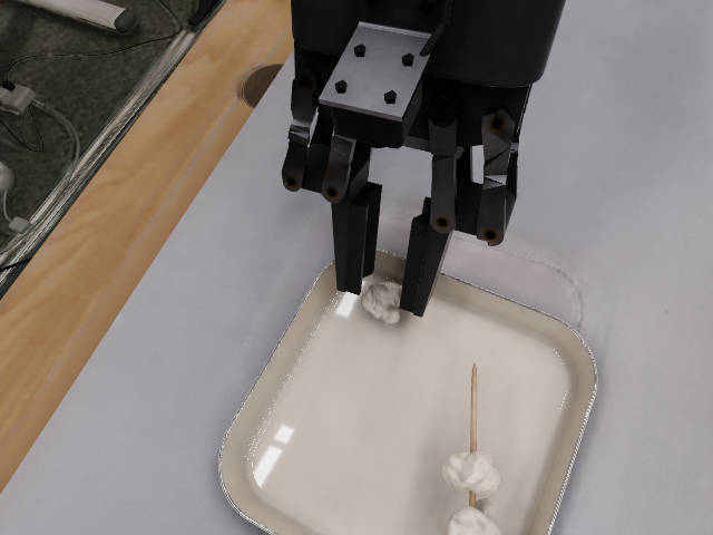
Looking through the camera, the tan wooden skewer at 472,399 is about 23 centimetres away.
From the lens, the surface at 566,450 is about 25 centimetres away.
From where the picture was taken, the surface at 648,28 is about 38 centimetres away.
The estimated depth of the surface at 445,332 from the camera is 29 centimetres.
Measured point to point, the tan wooden skewer at 472,399 and the surface at 148,446 are 17 centimetres apart.
The surface at 11,310 and the surface at 442,431 sit about 29 centimetres from each other.
Of the surface at 148,446 and the surface at 11,310, the camera is closer to the surface at 148,446.
The distance between the lens and the surface at 605,25 is 38 centimetres.
